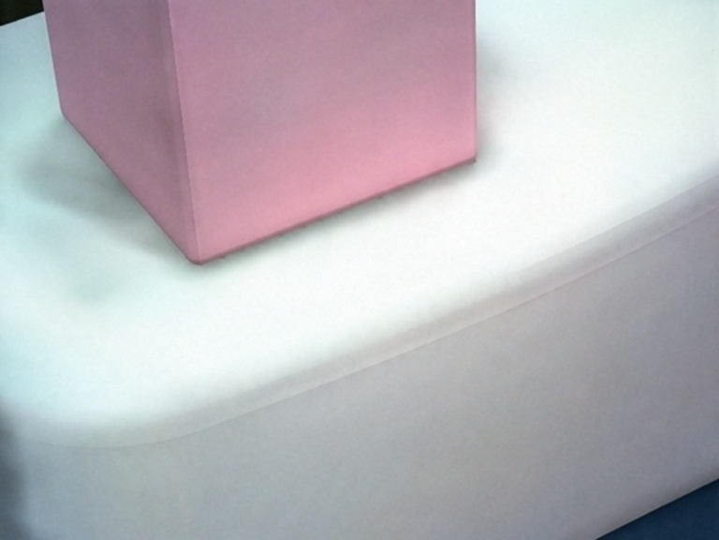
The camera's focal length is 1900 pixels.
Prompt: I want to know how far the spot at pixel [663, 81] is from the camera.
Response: About 433 mm.

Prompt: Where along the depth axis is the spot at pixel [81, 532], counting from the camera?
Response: About 370 mm.

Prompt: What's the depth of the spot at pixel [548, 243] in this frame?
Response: About 389 mm.

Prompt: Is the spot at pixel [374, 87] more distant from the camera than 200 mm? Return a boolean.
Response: True

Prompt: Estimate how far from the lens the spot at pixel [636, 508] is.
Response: About 453 mm.

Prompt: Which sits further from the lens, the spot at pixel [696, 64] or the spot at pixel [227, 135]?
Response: The spot at pixel [696, 64].

